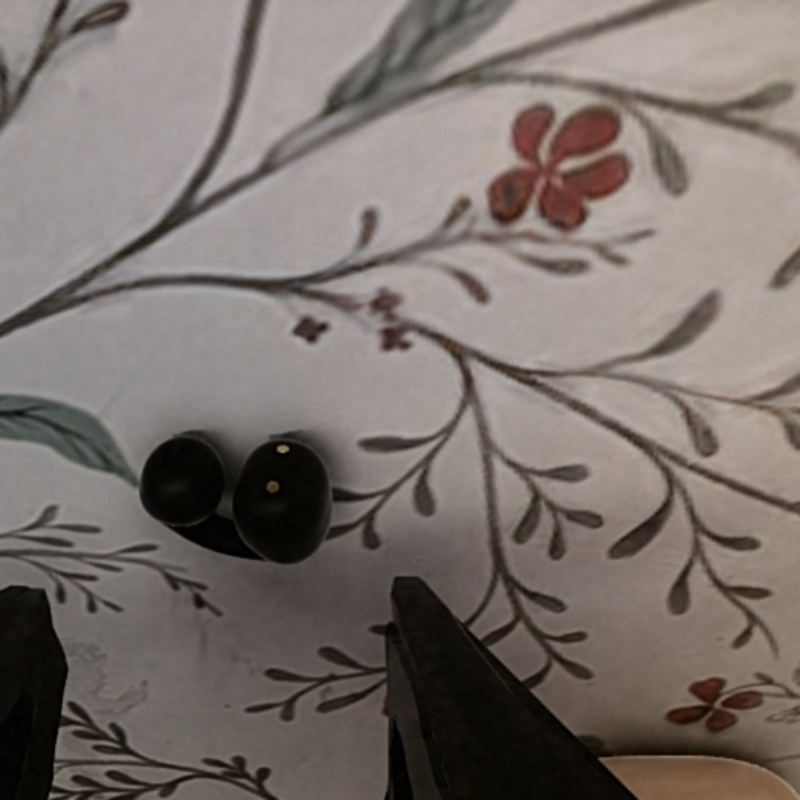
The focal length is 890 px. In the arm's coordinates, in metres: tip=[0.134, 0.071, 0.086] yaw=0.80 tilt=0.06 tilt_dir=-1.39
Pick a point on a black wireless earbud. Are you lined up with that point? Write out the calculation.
Black wireless earbud: at (294, 504)
Going straight down, the gripper lands at: (242, 494)
Error right in the image: about 0.008 m
Error up in the image: about 0.010 m
Image right, in the arm's axes = (cos(yaw), sin(yaw)) = (cos(0.80), sin(0.80)) = (0.697, 0.717)
Image up, in the arm's axes = (-sin(yaw), cos(yaw)) = (-0.717, 0.697)
Move = error right * image right + error up * image up = 0.008 * (0.697, 0.717) + 0.010 * (-0.717, 0.697) = (-0.002, 0.013) m
Target = tip + move = (0.134, 0.071) + (-0.002, 0.013) = (0.132, 0.084) m
Distance to move = sqrt((-0.002)^2 + 0.013^2) = 0.013 m
Lined up (within 0.02 m)? 0.013 < 0.02, so yes
